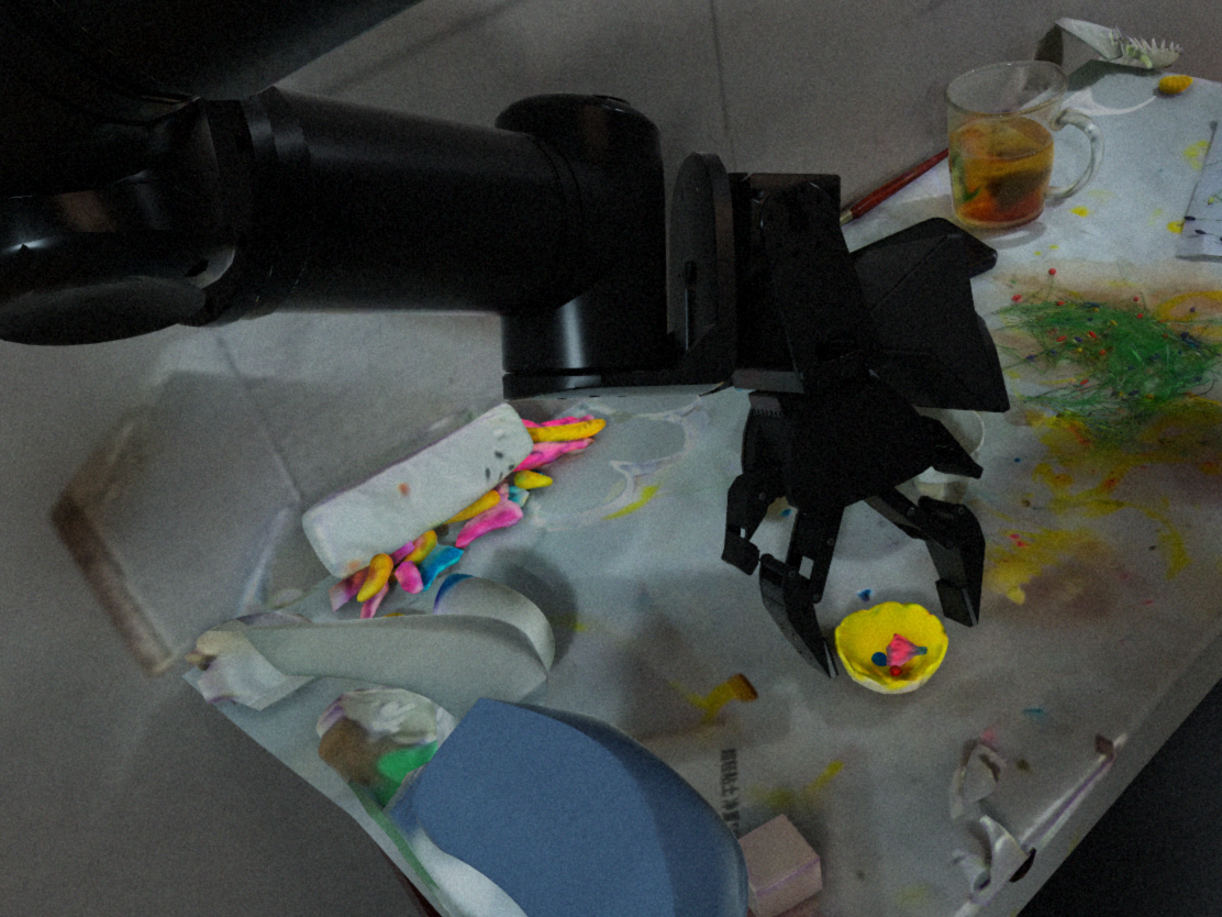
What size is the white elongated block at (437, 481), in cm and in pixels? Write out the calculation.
Actual size ≈ 15.8 cm
Opposite edges: (313, 548), (529, 433)
Size in pixels = √((529 - 313)² + (548 - 433)²) = 245 px
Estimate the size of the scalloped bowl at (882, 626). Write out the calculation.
Actual size ≈ 5.7 cm
Opposite edges: (843, 663), (945, 631)
Size in pixels = √((945 - 843)² + (663 - 631)²) = 107 px
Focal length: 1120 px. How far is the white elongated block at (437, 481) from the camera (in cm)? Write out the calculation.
Distance = focal length × actual size / size in pixels = 1120 × 15.8 / 245 = 72.2 cm
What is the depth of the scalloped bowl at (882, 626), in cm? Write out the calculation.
Distance = focal length × actual size / size in pixels = 1120 × 5.7 / 107 = 59.7 cm
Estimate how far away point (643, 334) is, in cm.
49.1
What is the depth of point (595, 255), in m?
0.466
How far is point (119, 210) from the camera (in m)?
0.261
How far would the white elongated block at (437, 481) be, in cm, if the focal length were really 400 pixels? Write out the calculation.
Distance = focal length × actual size / size in pixels = 400 × 15.8 / 245 = 25.8 cm
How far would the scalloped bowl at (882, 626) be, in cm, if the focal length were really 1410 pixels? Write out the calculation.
Distance = focal length × actual size / size in pixels = 1410 × 5.7 / 107 = 75.1 cm
